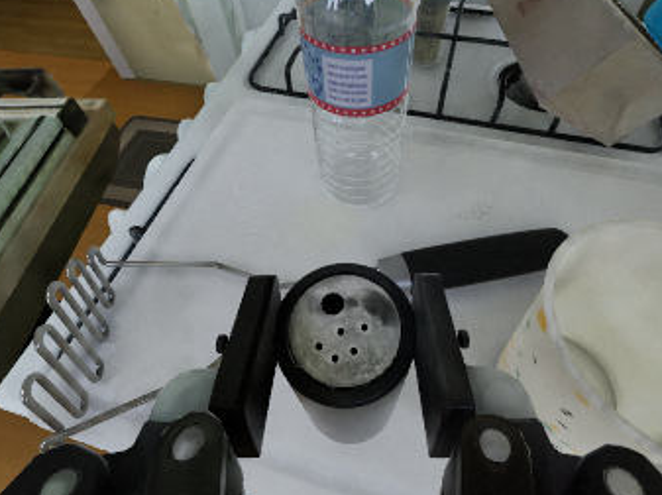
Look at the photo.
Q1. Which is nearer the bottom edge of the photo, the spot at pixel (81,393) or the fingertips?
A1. the spot at pixel (81,393)

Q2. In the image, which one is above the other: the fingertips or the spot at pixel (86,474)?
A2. the fingertips

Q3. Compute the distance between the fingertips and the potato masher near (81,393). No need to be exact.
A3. approximately 19 cm

